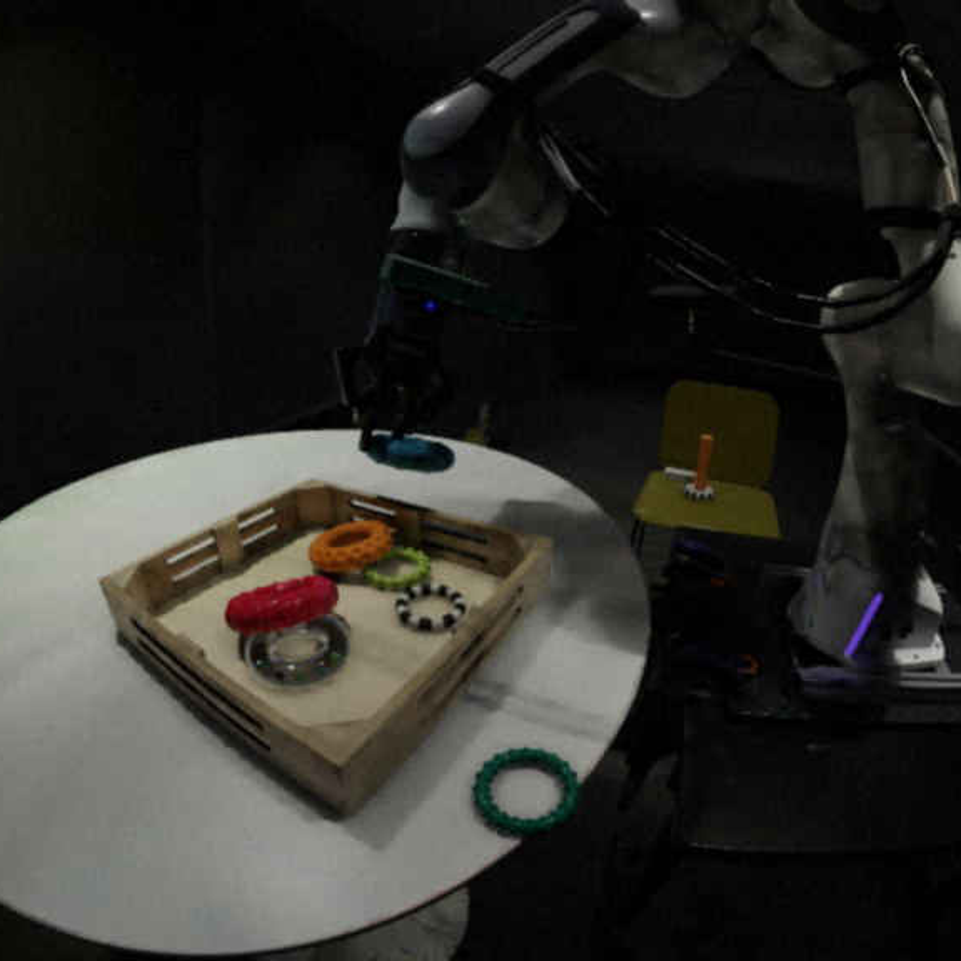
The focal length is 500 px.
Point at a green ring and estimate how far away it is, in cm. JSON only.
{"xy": [499, 821], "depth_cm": 22.9}
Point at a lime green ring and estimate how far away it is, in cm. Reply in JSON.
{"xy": [412, 581], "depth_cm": 45.9}
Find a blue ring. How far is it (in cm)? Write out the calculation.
Location: (406, 449)
Endpoints: (368, 448), (455, 459)
Apparent size = sqrt((455 - 368)^2 + (459 - 448)^2) = 88 px
Actual size: about 8.9 cm
Depth = focal length * actual size / apparent size = 500 * 8.9 / 88 = 50.6 cm
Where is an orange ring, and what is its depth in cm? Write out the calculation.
Location: (341, 549)
Endpoints: (310, 559), (393, 532)
Apparent size = sqrt((393 - 310)^2 + (559 - 532)^2) = 87 px
Actual size: about 8.7 cm
Depth = focal length * actual size / apparent size = 500 * 8.7 / 87 = 50.0 cm
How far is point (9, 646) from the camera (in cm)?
34.7
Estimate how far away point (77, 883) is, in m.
0.17
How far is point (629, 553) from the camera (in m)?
0.51
